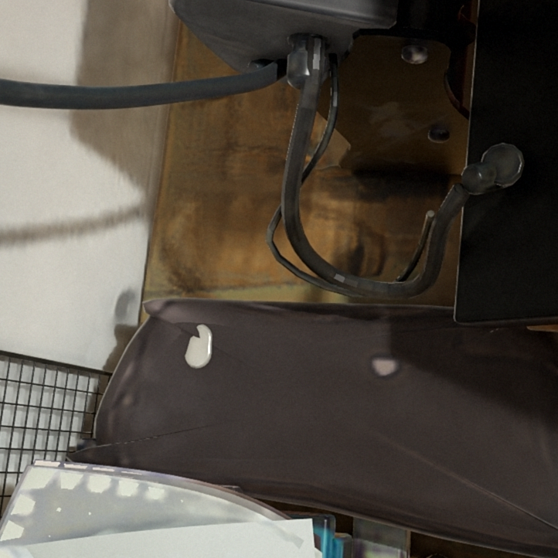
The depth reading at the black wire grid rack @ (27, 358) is 681 mm.
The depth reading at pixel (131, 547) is 541 mm.
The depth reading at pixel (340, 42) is 551 mm.
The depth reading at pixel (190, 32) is 854 mm.
